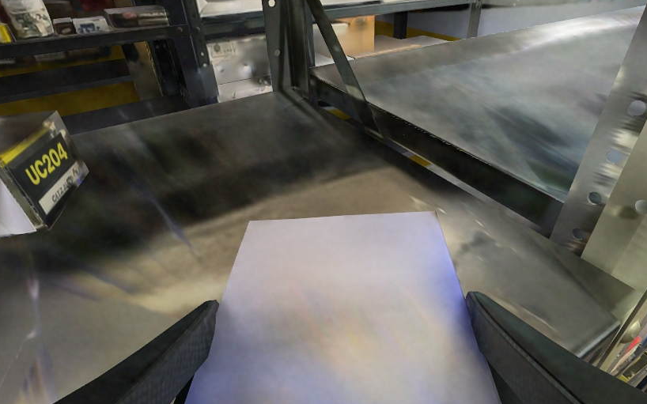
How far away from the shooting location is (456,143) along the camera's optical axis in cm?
29.1

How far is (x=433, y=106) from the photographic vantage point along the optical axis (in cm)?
35.7

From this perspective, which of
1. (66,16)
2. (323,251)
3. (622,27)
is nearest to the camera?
(323,251)

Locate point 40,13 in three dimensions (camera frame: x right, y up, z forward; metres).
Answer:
(-0.535, 0.357, 0.755)

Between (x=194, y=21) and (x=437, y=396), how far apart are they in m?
0.959

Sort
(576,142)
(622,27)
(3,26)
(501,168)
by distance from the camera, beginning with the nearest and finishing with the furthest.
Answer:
1. (501,168)
2. (576,142)
3. (622,27)
4. (3,26)

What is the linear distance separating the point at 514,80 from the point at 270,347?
43.6 cm

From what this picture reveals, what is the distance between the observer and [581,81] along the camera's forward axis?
0.404 m

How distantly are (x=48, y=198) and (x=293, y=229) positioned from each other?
22.5 cm

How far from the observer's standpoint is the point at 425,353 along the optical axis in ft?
0.268

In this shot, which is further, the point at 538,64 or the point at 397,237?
the point at 538,64

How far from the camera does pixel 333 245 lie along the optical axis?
4.51 inches

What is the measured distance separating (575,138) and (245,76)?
2.799ft

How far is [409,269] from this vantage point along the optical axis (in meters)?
0.104

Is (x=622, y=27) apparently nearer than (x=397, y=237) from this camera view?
No

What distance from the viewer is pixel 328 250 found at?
0.370ft

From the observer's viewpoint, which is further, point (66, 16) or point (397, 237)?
point (66, 16)

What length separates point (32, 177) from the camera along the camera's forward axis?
251 millimetres

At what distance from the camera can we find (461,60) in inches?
19.26

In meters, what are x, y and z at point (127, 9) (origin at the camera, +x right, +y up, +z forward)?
(-0.427, 0.423, 0.861)

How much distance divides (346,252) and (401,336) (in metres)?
0.032

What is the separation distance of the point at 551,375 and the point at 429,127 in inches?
11.05

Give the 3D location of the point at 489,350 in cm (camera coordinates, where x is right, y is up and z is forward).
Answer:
(3.5, -3.2, 7.7)
